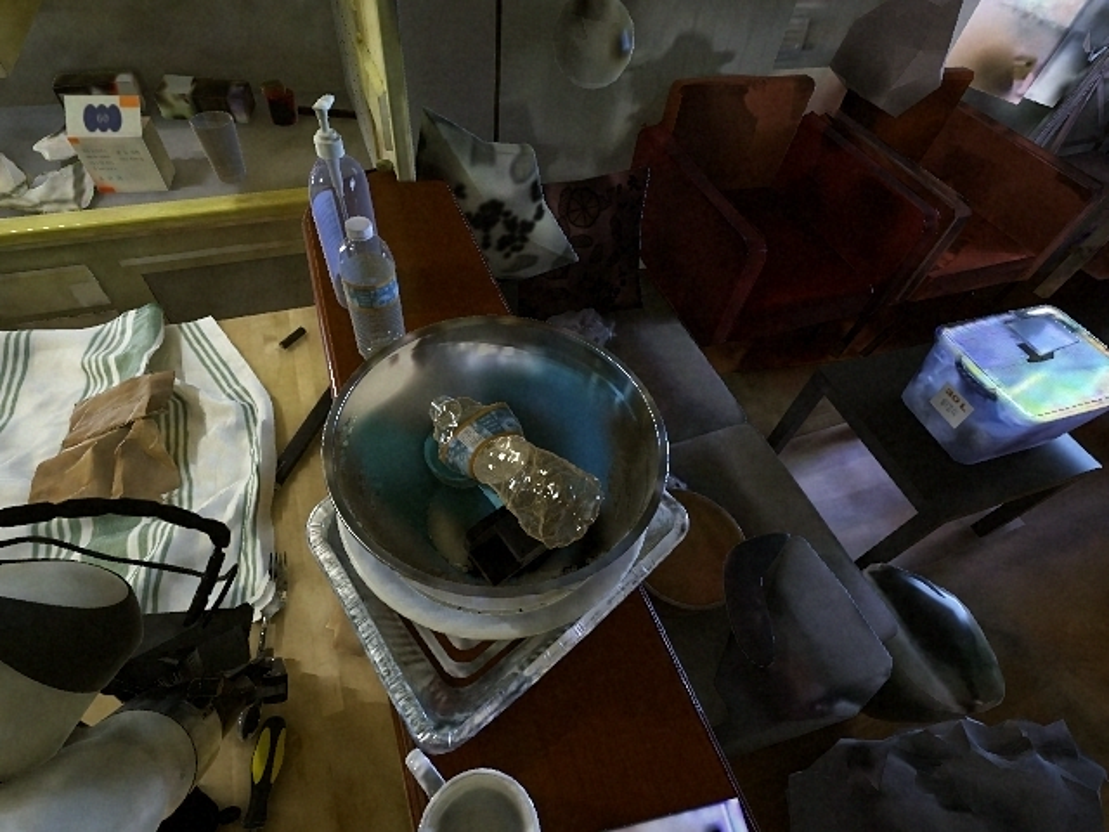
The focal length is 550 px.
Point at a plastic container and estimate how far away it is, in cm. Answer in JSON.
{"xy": [1056, 385], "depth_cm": 140.9}
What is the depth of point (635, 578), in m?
0.529
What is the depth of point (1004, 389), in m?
1.386
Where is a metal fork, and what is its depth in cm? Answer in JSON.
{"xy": [276, 605], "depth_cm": 69.0}
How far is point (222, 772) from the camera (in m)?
0.586
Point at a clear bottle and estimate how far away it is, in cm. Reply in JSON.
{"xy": [527, 487], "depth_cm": 40.6}
